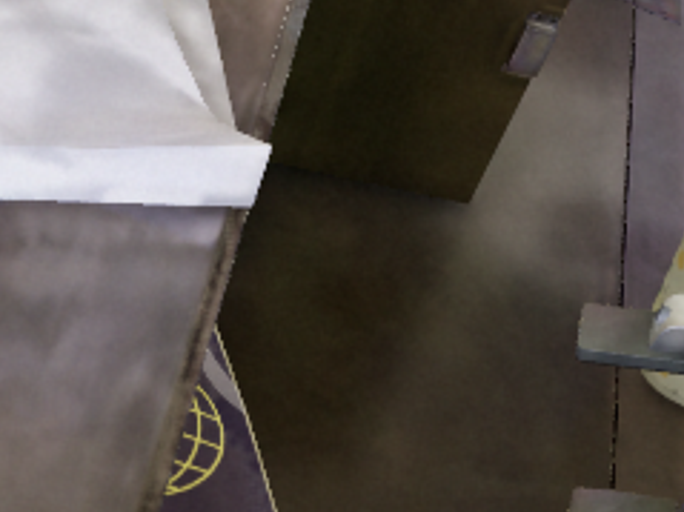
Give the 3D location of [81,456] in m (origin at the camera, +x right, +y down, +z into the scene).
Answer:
(-0.069, 0.054, 0.553)

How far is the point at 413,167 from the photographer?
42.91 inches

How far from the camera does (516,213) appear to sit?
1.124m

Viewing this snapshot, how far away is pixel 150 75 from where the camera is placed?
67.2cm

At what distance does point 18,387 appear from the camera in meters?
0.563

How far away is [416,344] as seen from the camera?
1018 mm

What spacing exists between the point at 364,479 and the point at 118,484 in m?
0.398

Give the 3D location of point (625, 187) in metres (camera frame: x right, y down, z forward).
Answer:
(0.166, -0.040, 1.180)

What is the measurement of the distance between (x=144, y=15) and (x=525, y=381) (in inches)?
15.48

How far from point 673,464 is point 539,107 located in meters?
0.278

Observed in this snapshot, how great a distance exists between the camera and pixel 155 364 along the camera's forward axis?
586mm

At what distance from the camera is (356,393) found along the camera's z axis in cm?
97.8

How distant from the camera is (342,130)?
1.069 meters

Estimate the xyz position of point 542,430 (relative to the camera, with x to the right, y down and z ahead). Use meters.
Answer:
(0.099, 0.087, 1.002)

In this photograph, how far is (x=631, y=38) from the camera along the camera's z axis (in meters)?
1.302
